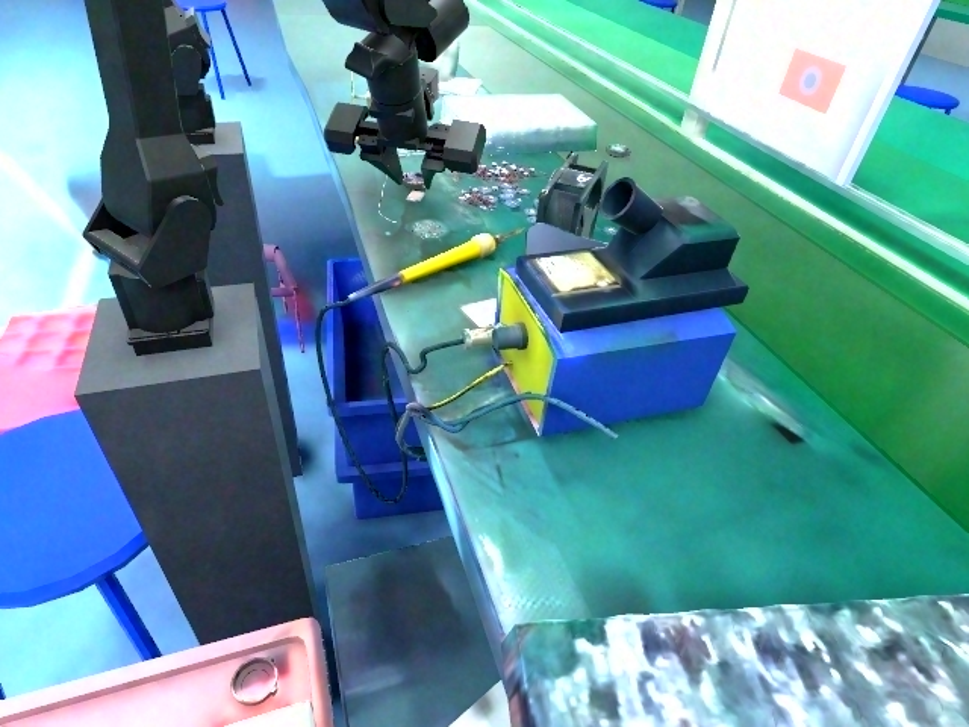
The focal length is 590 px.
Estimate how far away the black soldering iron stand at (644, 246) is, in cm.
43.6
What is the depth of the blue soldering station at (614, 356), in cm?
48.6
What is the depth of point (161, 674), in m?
0.501
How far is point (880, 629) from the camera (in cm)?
34.0
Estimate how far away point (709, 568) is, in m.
0.388
